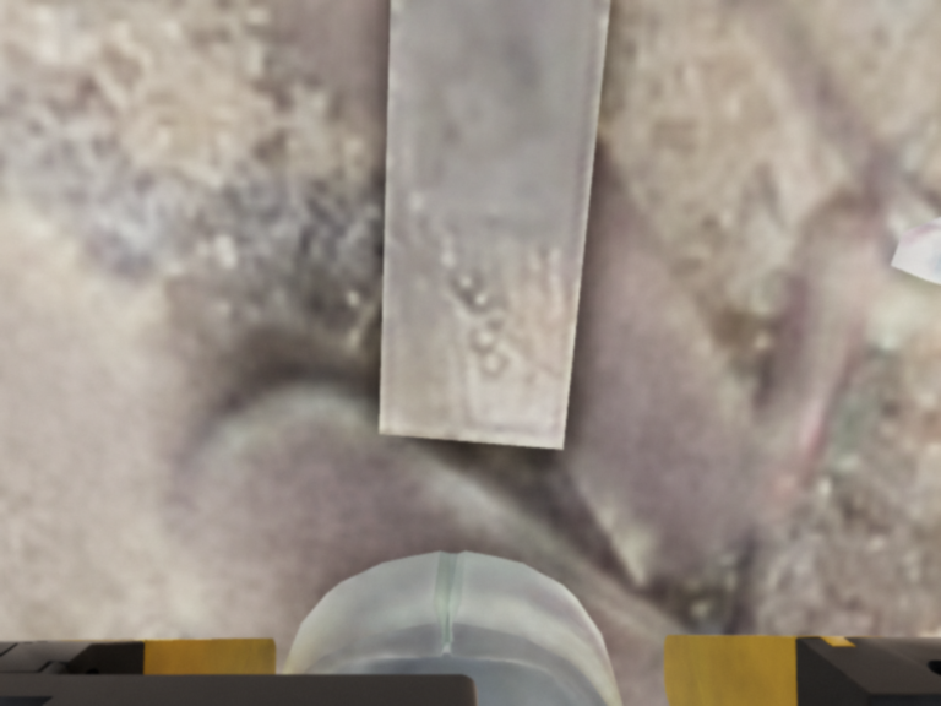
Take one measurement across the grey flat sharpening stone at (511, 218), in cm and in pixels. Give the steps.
Real span ~ 4.7 cm
Endpoints: (384, 208), (586, 225)
Span in pixels = sqrt((586 - 384)**2 + (225 - 208)**2) = 203 px
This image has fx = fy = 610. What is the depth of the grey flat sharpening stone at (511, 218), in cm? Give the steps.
Distance = focal length * real span / span in pixels = 610 * 4.7 / 203 = 14.1 cm
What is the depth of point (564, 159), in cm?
14.0
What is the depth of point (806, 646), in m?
0.091
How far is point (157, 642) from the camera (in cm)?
9.7
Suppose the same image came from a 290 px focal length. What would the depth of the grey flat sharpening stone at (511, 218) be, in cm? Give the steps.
Distance = focal length * real span / span in pixels = 290 * 4.7 / 203 = 6.7 cm
